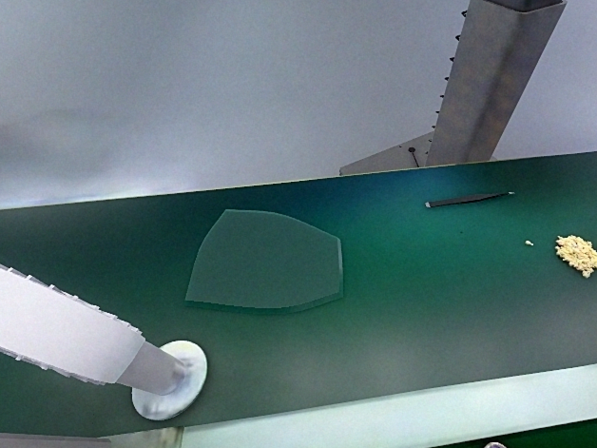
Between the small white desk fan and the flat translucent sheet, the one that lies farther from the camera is the flat translucent sheet.
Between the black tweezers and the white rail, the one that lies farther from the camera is the black tweezers.
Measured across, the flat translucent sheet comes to 0.18 meters.
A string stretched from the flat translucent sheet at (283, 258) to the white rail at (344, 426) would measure 0.18 meters.
